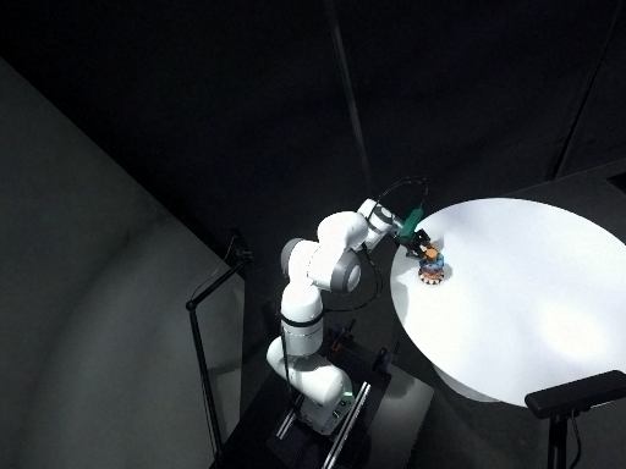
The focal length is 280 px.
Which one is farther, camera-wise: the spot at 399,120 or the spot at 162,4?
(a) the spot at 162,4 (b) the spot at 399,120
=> (b) the spot at 399,120
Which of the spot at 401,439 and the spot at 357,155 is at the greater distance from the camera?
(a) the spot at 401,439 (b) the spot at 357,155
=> (b) the spot at 357,155
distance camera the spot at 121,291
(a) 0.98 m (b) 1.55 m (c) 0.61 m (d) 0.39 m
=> (b) 1.55 m
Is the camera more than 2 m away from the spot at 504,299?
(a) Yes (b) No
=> (b) No
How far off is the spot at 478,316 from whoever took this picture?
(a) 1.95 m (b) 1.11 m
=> (b) 1.11 m
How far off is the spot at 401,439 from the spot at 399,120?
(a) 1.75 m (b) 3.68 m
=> (a) 1.75 m
